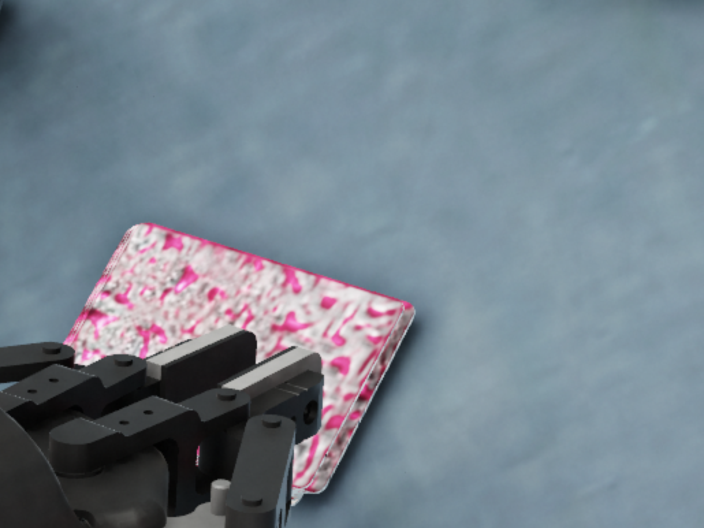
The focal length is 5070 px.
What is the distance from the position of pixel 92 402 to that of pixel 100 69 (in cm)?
19.9

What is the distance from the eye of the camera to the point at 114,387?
1249 millimetres

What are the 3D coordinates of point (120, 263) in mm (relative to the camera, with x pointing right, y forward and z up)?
(-62, 1370, 0)

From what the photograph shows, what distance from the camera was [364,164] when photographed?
4.497 feet

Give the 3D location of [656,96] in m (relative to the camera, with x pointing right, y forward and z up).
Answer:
(0.081, 1.348, 0.045)

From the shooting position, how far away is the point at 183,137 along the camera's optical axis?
1397mm

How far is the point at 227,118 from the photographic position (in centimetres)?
139.5

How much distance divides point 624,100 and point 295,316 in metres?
0.105

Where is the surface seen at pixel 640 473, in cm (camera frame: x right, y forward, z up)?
(7.3, 129.1, -5.3)

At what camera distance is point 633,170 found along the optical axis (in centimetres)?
133.8

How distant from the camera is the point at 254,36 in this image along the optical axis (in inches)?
55.36

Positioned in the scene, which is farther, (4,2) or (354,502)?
(4,2)

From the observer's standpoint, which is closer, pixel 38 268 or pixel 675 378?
pixel 675 378

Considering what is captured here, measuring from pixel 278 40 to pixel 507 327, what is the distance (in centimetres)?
12.5

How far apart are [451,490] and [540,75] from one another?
125 millimetres

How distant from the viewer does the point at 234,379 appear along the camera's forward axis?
4.129ft

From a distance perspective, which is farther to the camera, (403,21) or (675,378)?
(403,21)

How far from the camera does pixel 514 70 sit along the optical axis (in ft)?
4.490

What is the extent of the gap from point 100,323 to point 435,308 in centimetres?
9.3

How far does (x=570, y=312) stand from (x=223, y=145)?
123 millimetres

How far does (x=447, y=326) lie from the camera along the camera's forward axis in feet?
4.378
